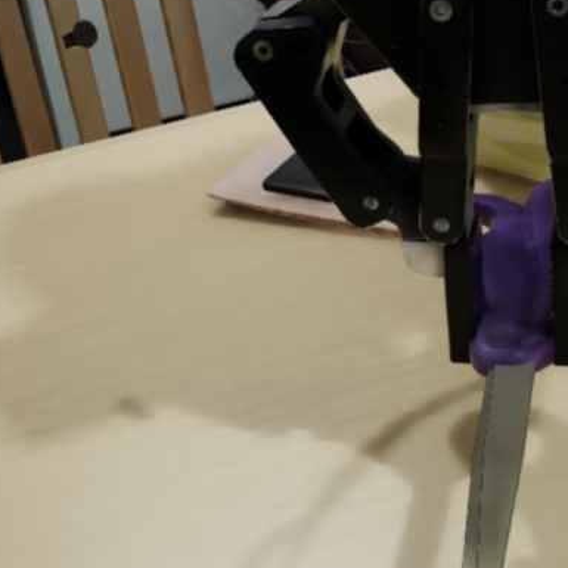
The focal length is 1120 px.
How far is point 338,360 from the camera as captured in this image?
424 millimetres

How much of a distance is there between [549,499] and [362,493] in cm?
5.8

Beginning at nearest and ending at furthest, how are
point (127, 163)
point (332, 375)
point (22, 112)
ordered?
point (332, 375), point (127, 163), point (22, 112)

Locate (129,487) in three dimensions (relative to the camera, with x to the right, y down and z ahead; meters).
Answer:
(-0.051, 0.068, 0.372)

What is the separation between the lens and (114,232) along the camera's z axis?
55.0cm

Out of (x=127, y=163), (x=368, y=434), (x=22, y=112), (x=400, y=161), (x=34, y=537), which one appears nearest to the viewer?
(x=400, y=161)

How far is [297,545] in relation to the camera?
0.337 metres

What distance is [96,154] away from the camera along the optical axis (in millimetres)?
646

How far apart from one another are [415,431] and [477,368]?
0.267ft

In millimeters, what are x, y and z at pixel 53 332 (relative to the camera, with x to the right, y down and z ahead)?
(-96, 20, 470)

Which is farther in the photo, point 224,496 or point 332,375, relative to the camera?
point 332,375

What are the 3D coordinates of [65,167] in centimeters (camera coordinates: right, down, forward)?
(-12.3, -6.5, 63.4)

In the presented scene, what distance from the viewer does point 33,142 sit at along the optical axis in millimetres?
912

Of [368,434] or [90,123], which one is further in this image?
[90,123]

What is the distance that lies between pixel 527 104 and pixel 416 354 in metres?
0.167

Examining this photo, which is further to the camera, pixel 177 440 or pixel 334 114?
pixel 177 440

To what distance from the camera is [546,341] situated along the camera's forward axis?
30.1cm

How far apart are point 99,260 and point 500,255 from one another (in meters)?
0.236

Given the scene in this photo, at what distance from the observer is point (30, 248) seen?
1.791ft

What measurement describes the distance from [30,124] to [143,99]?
9.5 cm

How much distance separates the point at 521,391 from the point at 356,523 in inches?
3.23

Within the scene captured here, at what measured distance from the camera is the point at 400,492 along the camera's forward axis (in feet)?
1.158

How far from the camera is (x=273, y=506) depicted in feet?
1.163
